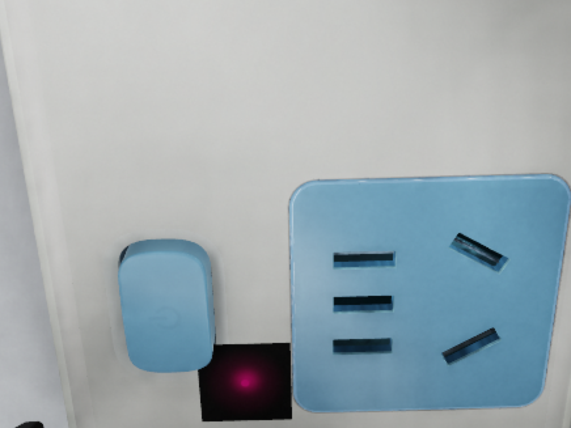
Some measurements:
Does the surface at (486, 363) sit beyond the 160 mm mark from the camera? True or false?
False.
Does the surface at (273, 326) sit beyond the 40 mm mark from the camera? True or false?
True.
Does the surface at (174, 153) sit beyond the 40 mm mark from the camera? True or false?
True.
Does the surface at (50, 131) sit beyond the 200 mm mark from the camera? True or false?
False.
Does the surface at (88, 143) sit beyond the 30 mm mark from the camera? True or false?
True.
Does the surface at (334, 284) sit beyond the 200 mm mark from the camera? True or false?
False.
